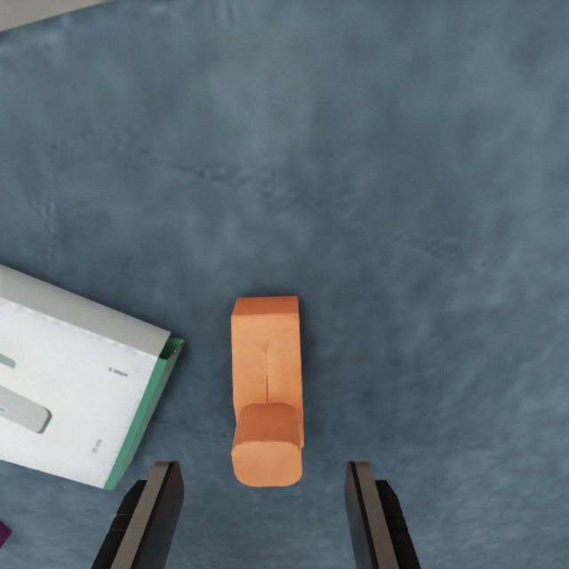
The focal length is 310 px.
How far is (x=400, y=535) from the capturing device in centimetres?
8.8

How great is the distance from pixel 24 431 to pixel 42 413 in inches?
0.77

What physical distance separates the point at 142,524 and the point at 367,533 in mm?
63

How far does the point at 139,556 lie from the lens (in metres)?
0.080

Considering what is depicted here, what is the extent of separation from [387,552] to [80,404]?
0.154m

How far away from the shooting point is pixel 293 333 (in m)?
0.138

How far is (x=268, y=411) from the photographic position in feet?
0.433

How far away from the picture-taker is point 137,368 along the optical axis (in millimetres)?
148

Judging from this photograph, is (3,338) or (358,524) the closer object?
(358,524)

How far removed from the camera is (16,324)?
5.44 inches

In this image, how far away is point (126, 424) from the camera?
164 mm

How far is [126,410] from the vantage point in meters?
0.160

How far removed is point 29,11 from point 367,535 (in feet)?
3.578

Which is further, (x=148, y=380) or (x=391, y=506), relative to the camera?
(x=148, y=380)

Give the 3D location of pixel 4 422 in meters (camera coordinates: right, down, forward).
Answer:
(-0.150, 0.074, 0.164)

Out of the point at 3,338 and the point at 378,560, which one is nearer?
the point at 378,560

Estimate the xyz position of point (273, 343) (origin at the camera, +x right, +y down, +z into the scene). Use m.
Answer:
(-0.005, 0.027, 0.138)
